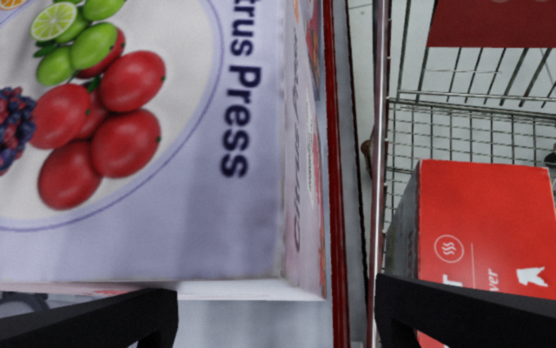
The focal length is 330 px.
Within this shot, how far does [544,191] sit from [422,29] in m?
1.101

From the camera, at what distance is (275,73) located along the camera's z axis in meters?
0.081

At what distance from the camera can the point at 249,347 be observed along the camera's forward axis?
0.723 ft

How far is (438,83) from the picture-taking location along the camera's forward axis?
42.63 inches

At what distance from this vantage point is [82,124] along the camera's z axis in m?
0.085

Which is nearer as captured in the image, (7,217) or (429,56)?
(7,217)

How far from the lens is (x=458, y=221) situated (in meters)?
0.259

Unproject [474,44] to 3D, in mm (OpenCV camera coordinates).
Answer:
(269, -176, 450)

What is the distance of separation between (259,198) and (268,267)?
0.046 feet

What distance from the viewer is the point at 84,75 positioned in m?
0.092

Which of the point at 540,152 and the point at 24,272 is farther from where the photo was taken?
the point at 540,152

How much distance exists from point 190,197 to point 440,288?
0.054 metres

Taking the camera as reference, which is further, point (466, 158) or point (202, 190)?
point (466, 158)

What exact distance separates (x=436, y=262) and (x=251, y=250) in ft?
0.744

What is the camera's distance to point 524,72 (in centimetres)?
101.8

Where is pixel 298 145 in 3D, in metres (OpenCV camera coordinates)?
(0.006, -0.008, 0.096)

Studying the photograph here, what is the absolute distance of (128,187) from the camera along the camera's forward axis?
0.076 meters

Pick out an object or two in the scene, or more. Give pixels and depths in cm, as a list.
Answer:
- wire shopping cart (506,15): 41.2 cm
